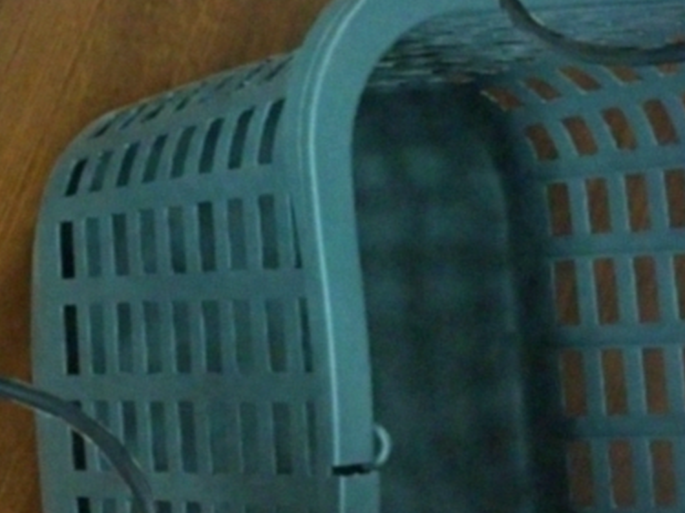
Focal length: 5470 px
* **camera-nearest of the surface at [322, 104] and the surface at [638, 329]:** the surface at [322, 104]
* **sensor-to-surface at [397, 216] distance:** 7.0 feet
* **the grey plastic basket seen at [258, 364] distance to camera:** 6.2 feet
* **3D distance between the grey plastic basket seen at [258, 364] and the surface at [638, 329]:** 0.9 feet
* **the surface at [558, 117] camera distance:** 7.0 feet
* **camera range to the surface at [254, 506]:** 6.9 feet
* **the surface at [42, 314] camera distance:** 6.7 feet
